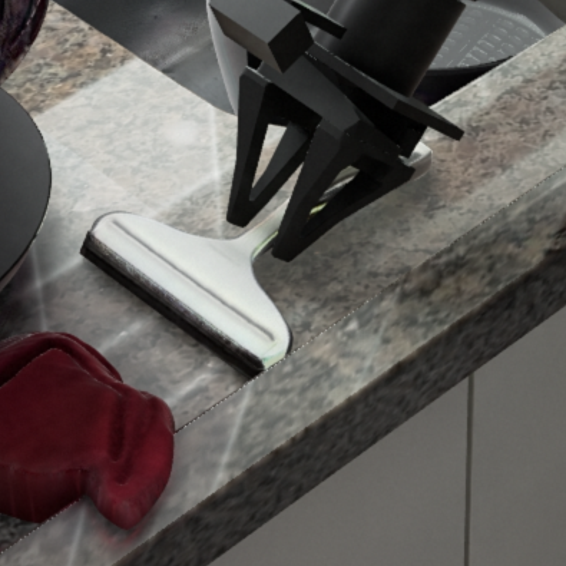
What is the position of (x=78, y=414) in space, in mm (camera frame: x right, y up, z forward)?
(-93, -60, 1138)

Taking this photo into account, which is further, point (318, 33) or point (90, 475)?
point (318, 33)

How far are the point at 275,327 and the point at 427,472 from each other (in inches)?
7.09

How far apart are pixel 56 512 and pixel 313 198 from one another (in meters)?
0.21

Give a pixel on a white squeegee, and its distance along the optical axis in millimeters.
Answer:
(240, 314), 1210 millimeters

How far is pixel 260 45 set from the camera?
1.16 metres

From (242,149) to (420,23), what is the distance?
0.361ft

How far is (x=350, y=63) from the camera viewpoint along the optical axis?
1215 millimetres

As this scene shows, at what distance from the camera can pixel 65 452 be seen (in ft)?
3.70

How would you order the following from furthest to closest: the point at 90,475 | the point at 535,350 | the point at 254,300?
the point at 535,350
the point at 254,300
the point at 90,475

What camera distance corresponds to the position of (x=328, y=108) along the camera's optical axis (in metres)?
1.21

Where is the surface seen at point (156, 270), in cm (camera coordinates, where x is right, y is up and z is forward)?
(-6.2, 0.6, 123.7)

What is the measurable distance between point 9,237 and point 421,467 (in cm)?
26.3

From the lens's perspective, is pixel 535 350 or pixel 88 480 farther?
pixel 535 350

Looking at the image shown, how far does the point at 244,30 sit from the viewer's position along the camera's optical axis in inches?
45.63

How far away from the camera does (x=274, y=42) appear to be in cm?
114.9

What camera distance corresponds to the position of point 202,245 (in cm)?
124.7

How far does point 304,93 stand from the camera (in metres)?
1.22
